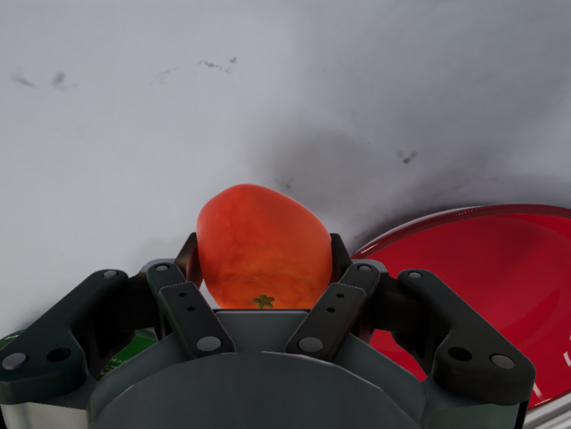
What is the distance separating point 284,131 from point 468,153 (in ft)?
0.371

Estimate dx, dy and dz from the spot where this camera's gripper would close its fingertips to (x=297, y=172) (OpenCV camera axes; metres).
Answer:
(0.017, -0.042, 0.057)

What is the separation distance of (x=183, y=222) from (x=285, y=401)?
0.234 metres

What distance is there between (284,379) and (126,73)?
0.206 m

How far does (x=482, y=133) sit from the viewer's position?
25.3cm

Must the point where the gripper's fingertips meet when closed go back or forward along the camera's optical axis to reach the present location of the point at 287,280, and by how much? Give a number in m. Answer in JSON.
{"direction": "back", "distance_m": 0.045}

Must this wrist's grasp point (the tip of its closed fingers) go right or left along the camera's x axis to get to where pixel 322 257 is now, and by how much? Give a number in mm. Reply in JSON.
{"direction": "right", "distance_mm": 25}

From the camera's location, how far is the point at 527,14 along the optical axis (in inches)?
8.43

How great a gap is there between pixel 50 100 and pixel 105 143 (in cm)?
3.6

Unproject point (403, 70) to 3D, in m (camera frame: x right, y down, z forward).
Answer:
(0.063, -0.077, 0.229)

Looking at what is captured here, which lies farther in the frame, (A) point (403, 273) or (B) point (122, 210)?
(B) point (122, 210)

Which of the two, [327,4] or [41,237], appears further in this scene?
[41,237]

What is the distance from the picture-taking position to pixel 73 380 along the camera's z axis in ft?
0.351

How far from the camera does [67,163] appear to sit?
0.841ft

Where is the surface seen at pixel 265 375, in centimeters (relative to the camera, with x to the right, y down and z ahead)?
(-0.3, 2.6, 6.8)

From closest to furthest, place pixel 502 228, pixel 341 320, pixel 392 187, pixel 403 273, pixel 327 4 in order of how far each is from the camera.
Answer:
pixel 341 320
pixel 403 273
pixel 327 4
pixel 392 187
pixel 502 228

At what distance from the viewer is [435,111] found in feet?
0.799

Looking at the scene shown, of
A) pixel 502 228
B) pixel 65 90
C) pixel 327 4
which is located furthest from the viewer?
pixel 502 228

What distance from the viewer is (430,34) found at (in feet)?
0.716

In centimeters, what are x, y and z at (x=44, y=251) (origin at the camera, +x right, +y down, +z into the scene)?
(-17.3, 2.7, 29.9)

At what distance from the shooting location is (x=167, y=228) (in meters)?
0.289

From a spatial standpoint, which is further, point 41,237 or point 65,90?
point 41,237

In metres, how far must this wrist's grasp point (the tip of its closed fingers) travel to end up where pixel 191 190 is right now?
0.087

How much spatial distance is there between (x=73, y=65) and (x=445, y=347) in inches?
8.69

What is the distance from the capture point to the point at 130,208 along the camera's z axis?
10.95 inches

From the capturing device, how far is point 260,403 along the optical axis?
62 millimetres
